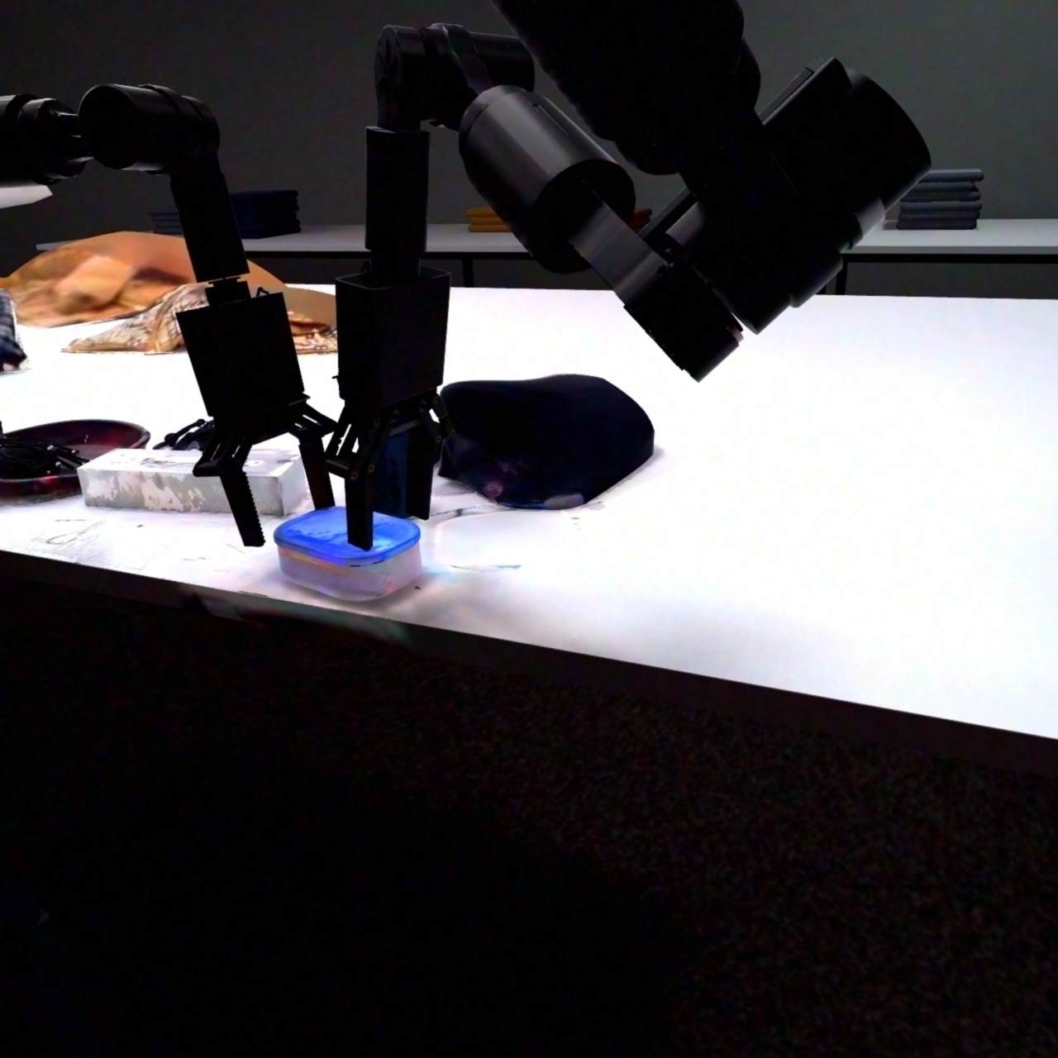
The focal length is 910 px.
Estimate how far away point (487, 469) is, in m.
1.028
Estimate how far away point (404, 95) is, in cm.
61.9
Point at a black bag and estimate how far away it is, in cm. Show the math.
Position in the image: (536, 438)
Opposite edges: (443, 441), (653, 441)
Size in the image = 653 - 443 = 210 px
Actual size ~ 25.9 cm
Depth = focal length * actual size / size in the image = 910 * 25.9 / 210 = 112.2 cm
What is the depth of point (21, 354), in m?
1.788
